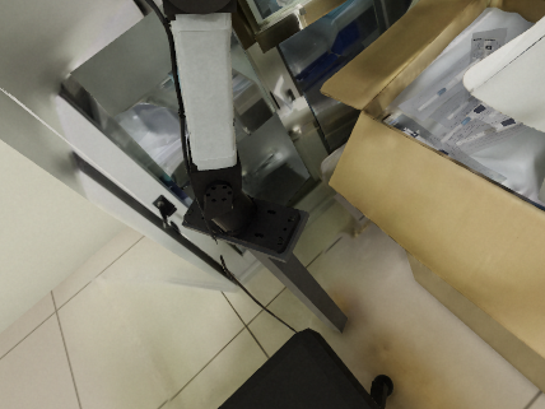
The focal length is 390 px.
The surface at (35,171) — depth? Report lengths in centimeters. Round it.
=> Measured from the camera, the surface at (35,171) is 131 cm away.
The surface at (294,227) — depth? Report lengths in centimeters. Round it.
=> Measured from the camera, the surface at (294,227) is 56 cm away.
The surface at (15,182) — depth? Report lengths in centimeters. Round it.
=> Measured from the camera, the surface at (15,182) is 130 cm away.
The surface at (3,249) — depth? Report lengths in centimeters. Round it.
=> Measured from the camera, the surface at (3,249) is 141 cm away.
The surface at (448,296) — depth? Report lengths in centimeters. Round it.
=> Measured from the camera, the surface at (448,296) is 88 cm away.
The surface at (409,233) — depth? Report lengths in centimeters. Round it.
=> Measured from the camera, the surface at (409,233) is 48 cm away.
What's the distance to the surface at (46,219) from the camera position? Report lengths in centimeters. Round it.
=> The surface at (46,219) has a depth from the camera of 143 cm.
